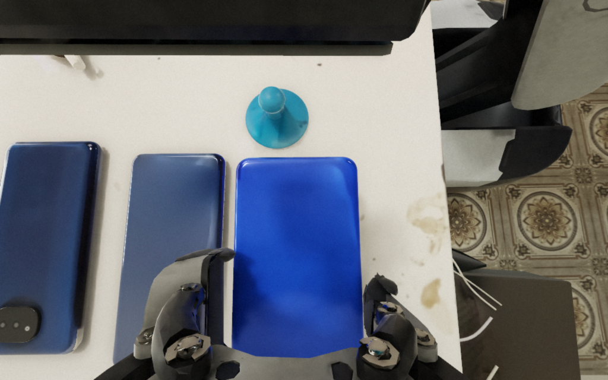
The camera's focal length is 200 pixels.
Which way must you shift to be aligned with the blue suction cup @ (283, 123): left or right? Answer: left
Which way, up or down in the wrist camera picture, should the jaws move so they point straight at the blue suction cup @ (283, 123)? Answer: up
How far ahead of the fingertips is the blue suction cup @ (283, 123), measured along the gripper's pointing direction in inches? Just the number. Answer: 1.4
